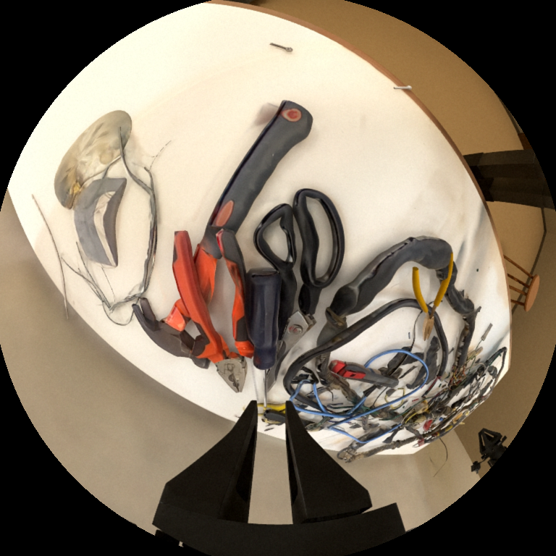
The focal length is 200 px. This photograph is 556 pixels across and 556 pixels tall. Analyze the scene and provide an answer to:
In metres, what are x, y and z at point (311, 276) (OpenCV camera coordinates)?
(0.029, -0.002, 0.167)

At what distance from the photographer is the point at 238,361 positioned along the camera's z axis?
7.92 inches

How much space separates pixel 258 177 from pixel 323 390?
0.261 m

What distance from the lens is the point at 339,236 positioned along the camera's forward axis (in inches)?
6.16

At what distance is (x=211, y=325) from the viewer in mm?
181

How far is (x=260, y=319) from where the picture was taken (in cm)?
16.3

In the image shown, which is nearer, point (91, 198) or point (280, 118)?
point (280, 118)

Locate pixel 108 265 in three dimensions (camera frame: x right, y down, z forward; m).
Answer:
(-0.204, -0.015, 0.174)

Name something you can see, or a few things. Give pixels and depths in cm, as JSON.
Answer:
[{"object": "orange handled combination pliers", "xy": [232, 360], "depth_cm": 19.9}, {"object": "grey cutter", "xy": [348, 373], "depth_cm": 21.0}, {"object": "black handled scissors", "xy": [302, 321], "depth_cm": 19.0}, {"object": "navy handled screwdriver", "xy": [267, 305], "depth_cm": 16.0}]

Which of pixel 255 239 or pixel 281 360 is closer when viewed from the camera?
pixel 255 239

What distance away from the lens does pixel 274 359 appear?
7.51 inches

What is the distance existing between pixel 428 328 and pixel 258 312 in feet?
0.711

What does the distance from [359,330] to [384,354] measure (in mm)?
89

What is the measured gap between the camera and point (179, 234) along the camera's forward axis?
14.0 centimetres

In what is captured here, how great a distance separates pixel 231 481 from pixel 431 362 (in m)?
0.324

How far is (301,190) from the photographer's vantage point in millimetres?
148

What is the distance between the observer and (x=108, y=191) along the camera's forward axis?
140mm

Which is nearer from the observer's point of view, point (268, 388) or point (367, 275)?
point (367, 275)
